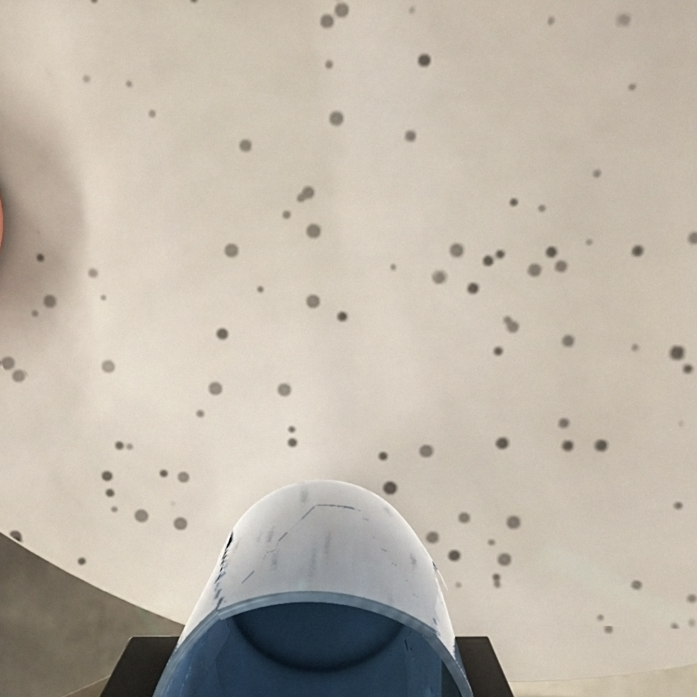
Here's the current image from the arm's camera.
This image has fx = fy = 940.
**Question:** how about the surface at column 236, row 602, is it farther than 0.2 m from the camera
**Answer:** No

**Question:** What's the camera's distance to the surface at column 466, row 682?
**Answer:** 0.103 m

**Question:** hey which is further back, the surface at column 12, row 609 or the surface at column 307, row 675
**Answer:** The surface at column 12, row 609

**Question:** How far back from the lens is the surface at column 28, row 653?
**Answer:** 0.823 m

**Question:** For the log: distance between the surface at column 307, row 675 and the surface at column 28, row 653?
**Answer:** 0.740 m

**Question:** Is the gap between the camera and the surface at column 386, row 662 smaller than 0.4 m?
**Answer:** Yes

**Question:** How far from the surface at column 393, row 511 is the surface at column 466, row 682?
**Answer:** 0.056 m

